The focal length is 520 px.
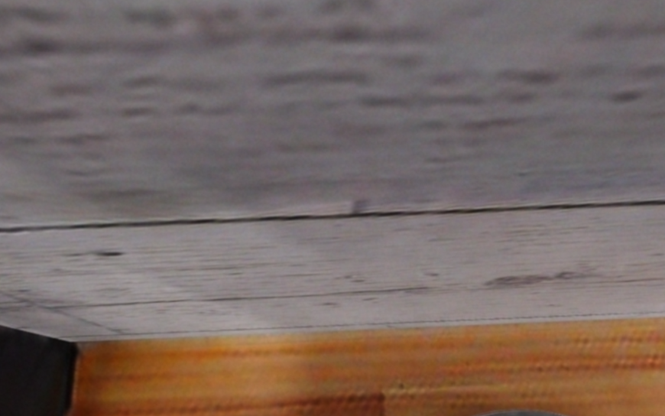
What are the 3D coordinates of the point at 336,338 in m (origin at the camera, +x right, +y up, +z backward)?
(0.001, -0.045, -0.181)

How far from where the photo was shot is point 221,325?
0.157 m

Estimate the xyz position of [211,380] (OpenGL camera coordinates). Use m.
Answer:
(-0.041, -0.058, -0.175)

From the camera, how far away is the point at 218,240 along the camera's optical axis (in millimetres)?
76

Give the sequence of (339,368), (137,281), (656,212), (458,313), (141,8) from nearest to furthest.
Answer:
(141,8) < (656,212) < (137,281) < (458,313) < (339,368)

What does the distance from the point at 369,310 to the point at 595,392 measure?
0.091 metres

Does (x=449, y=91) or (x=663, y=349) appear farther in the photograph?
(x=663, y=349)

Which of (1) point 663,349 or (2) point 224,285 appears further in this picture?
(1) point 663,349

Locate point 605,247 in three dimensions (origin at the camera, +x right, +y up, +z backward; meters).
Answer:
(0.047, -0.007, -0.090)

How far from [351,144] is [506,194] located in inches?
0.97

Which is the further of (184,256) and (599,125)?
(184,256)

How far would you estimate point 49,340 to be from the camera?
0.165 metres

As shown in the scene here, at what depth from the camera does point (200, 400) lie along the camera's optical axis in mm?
173

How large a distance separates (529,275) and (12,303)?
112mm

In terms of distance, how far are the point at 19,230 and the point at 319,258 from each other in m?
0.044

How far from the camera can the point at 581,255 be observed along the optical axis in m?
0.095

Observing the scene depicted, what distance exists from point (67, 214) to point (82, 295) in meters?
0.052

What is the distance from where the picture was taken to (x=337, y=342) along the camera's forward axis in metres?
0.180

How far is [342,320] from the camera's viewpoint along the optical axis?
6.26 inches

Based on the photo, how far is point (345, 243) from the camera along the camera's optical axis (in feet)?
0.265

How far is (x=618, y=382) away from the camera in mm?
177

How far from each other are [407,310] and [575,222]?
0.076 meters

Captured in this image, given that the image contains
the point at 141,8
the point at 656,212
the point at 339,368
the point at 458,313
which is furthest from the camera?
the point at 339,368
